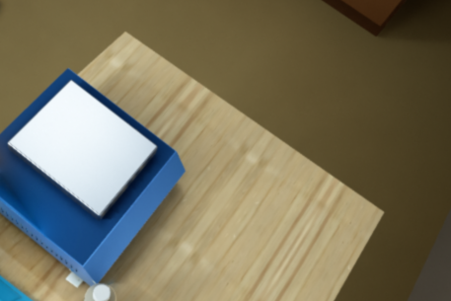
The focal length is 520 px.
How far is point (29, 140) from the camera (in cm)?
80.5
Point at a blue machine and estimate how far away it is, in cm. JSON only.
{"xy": [78, 214], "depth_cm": 80.0}
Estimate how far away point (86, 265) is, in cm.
77.8
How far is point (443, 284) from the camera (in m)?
1.661
